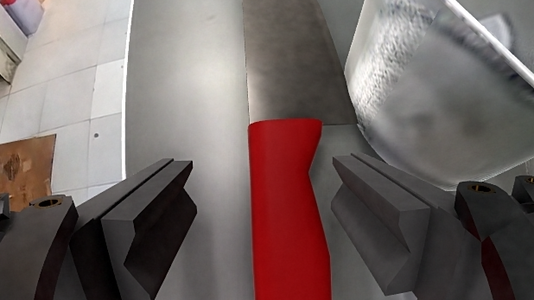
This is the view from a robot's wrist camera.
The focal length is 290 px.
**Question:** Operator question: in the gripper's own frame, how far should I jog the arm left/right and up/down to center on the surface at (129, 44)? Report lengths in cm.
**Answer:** Left by 8.5 centimeters; up by 7.0 centimeters.

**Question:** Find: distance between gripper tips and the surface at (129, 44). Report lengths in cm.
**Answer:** 13.1 centimeters.

